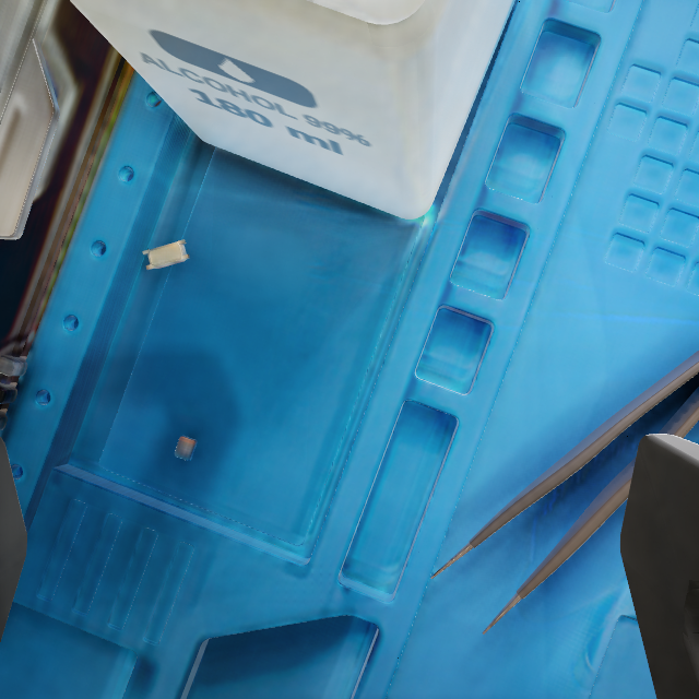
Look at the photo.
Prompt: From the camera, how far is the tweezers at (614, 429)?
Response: around 0.138 m

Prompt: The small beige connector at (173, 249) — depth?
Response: around 0.154 m

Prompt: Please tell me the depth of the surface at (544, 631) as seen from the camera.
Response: around 0.148 m

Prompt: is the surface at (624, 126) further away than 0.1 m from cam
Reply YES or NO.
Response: YES

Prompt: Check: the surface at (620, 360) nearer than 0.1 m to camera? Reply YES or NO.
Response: NO

